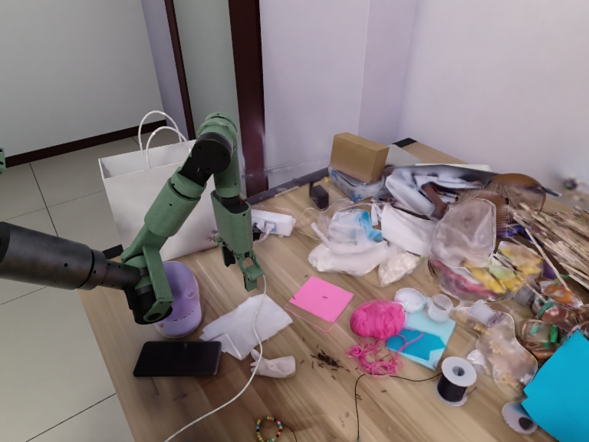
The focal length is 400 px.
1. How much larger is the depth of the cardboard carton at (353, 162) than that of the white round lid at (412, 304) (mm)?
Estimated 306mm.
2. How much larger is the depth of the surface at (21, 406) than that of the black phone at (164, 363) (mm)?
Estimated 710mm.
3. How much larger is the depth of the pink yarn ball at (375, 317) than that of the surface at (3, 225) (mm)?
Estimated 295mm.
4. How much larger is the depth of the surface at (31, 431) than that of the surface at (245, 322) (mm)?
Estimated 548mm.
